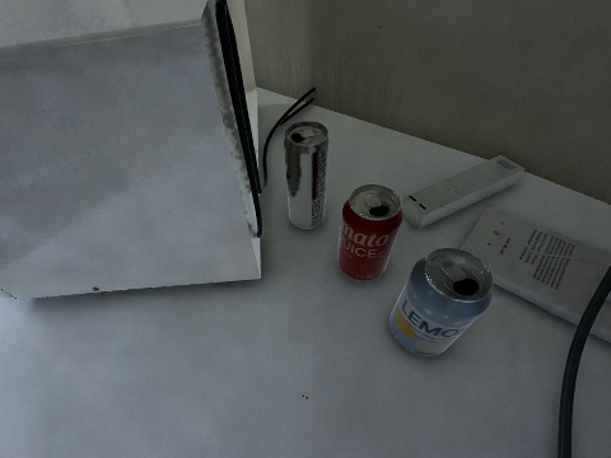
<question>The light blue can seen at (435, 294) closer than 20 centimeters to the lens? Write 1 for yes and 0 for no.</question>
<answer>0</answer>
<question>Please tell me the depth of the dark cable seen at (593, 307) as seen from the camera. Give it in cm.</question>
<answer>31.2 centimeters</answer>
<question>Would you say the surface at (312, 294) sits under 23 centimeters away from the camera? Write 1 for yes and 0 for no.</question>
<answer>0</answer>
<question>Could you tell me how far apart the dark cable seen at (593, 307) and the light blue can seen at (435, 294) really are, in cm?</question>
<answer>15.9 centimeters</answer>
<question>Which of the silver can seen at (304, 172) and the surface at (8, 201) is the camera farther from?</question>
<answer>the silver can seen at (304, 172)</answer>
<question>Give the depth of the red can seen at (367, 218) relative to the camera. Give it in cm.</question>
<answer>32.3 centimeters</answer>
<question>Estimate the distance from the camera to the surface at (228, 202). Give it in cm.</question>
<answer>28.1 centimeters</answer>
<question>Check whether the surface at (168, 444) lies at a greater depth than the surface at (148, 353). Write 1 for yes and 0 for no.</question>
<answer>0</answer>
